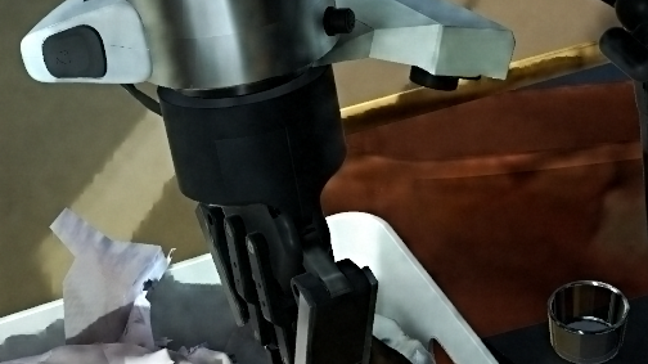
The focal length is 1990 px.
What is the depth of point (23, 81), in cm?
171.6
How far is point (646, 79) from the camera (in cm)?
130.8
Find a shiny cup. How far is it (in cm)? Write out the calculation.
Location: (603, 314)
Opposite edges: (549, 322), (626, 322)
Span in the image = 626 − 549 = 77 px
Actual span ≈ 5.3 cm
Distance from the camera = focal length × actual span ÷ span in the image = 1990 × 5.3 ÷ 77 = 137.0 cm
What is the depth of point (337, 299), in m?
0.825
